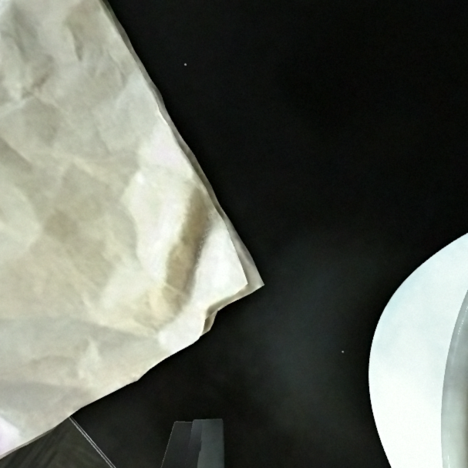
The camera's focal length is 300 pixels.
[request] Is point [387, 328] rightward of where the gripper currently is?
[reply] yes
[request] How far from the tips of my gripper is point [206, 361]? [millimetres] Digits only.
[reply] 43
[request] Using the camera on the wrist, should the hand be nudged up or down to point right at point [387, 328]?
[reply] up
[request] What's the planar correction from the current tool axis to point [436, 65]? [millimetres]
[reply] right 120 and up 159
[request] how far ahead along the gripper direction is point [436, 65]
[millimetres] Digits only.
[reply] 66
